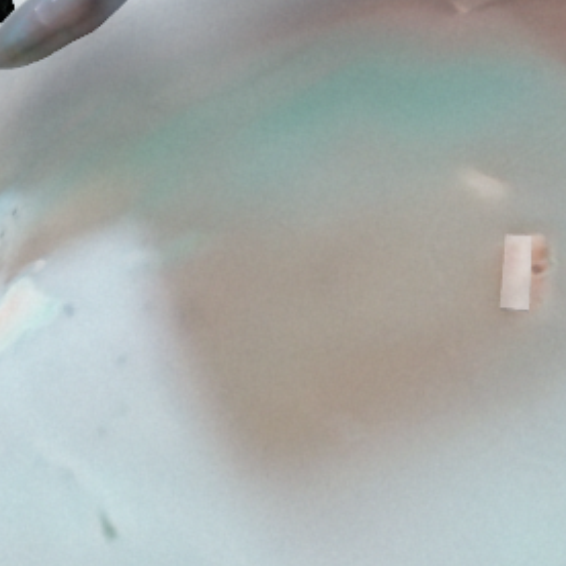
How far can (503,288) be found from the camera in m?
0.24

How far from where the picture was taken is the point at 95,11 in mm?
757

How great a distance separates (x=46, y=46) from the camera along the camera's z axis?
0.79m

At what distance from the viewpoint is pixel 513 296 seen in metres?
0.23
